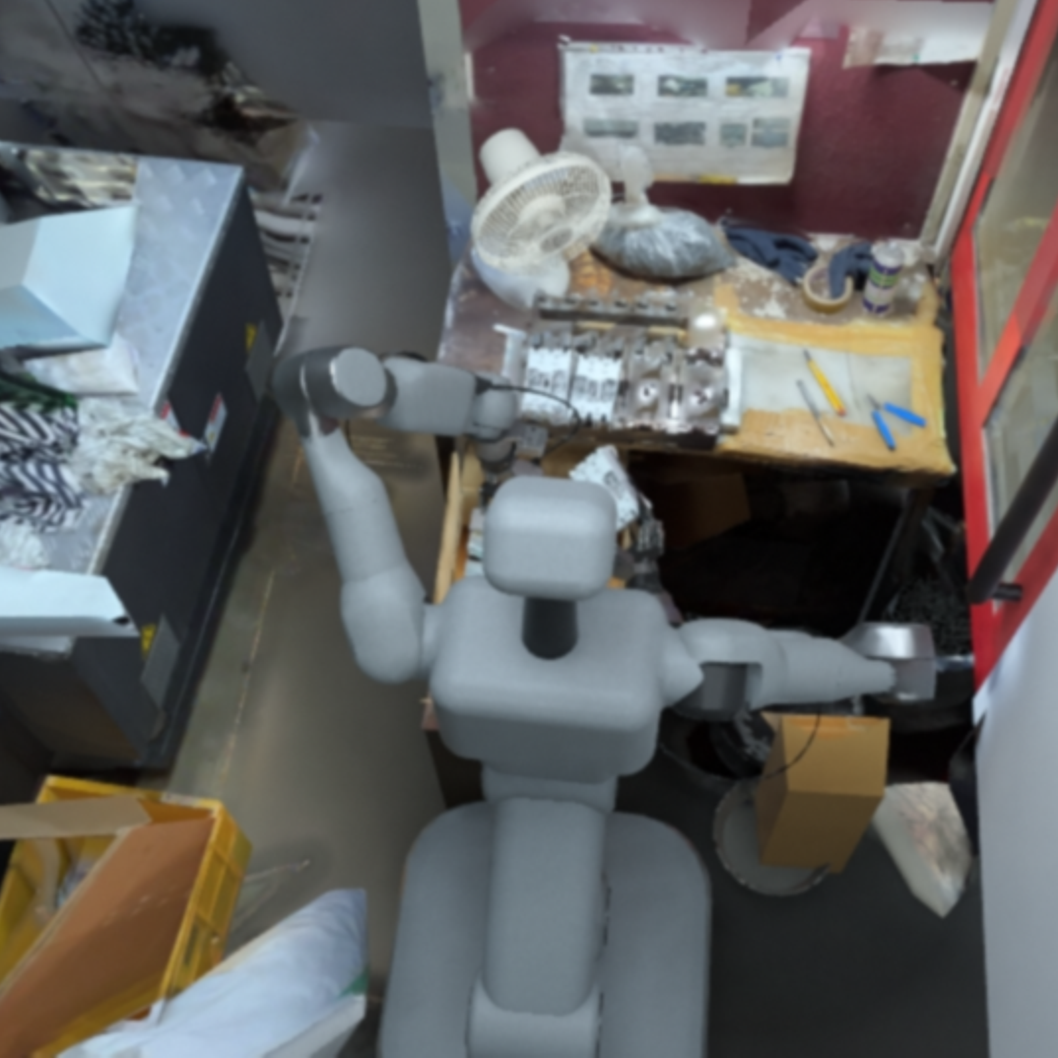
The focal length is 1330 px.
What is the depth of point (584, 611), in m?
1.717
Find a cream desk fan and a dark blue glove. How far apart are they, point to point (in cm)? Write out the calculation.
Cream desk fan: pixel (529, 211), depth ≈ 236.0 cm
Dark blue glove: pixel (791, 261), depth ≈ 260.2 cm
Difference across the image ≈ 50.8 cm
Depth difference = 260.2 - 236.0 = 24.2 cm
Total distance = √(difference across the image² + depth difference²) = √(50.8² + 24.2²) = 56.3 cm
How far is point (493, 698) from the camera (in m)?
1.667
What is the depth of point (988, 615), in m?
2.116
